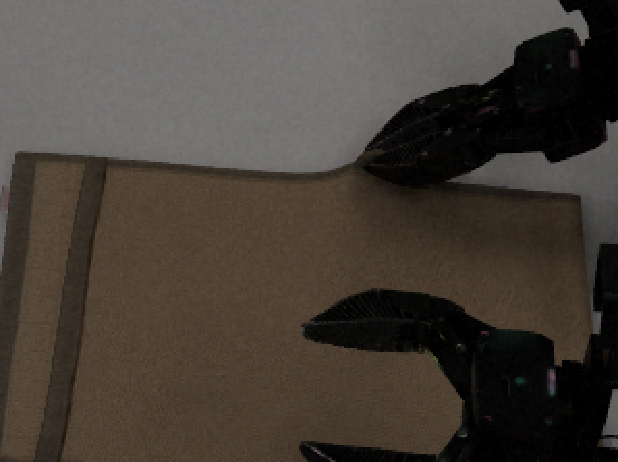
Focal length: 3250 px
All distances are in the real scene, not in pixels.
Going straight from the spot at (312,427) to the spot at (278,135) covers 32 centimetres.
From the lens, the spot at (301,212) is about 234 centimetres away.
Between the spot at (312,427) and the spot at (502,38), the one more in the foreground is the spot at (312,427).
